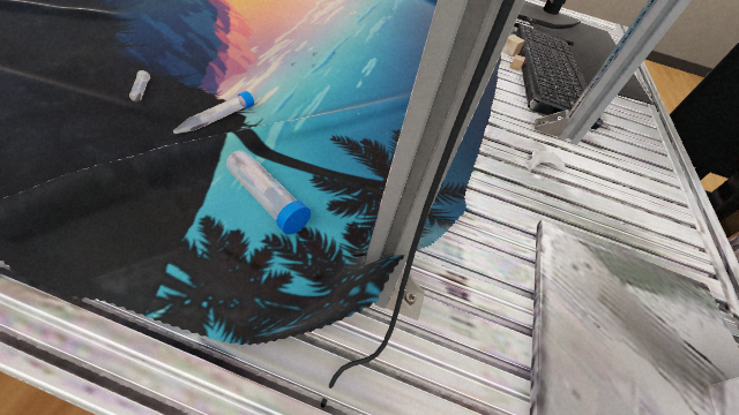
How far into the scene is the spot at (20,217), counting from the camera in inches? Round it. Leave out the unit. 12
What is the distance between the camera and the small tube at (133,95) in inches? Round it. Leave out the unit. 17
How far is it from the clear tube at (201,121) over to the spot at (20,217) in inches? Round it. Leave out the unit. 7
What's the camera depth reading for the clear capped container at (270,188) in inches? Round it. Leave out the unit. 14
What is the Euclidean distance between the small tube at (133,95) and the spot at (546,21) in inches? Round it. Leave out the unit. 35
